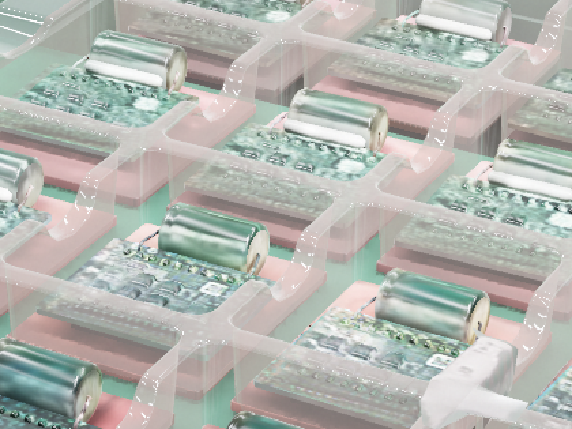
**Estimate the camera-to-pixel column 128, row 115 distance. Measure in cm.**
86.7

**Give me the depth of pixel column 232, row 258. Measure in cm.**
77.9

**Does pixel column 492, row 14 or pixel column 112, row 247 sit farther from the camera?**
pixel column 492, row 14

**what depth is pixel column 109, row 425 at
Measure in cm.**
72.2

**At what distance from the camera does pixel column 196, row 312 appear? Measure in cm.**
75.8

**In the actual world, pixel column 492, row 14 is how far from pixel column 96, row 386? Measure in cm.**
25.3

